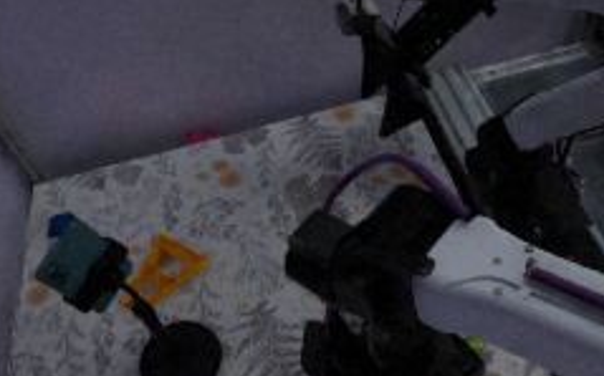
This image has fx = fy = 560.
The point at (x=253, y=140) and the black phone holder at (x=198, y=352): which of them is farther from the lens? Reply in plain English.
The point at (x=253, y=140) is the farther one.
The point at (x=342, y=119) and the teal phone at (x=64, y=268): which one is nearer to the camera? Reply in plain English.
The teal phone at (x=64, y=268), it seems.
whats closer to the camera the point at (x=579, y=364) or the point at (x=44, y=162)
Reply in plain English.
The point at (x=579, y=364), by the look of it.
Find the real distance, not the image one, between the teal phone at (x=64, y=268) and the black phone holder at (x=198, y=352). Reply in plain English.
Somewhere around 244 mm.
Roughly how far is the point at (x=446, y=71) from the point at (x=87, y=218) in the actual scene? Reply in plain English.
I get 690 mm.
What distance is the point at (x=188, y=228) from the camera at? Reply in plain English.
I'd say 899 mm.
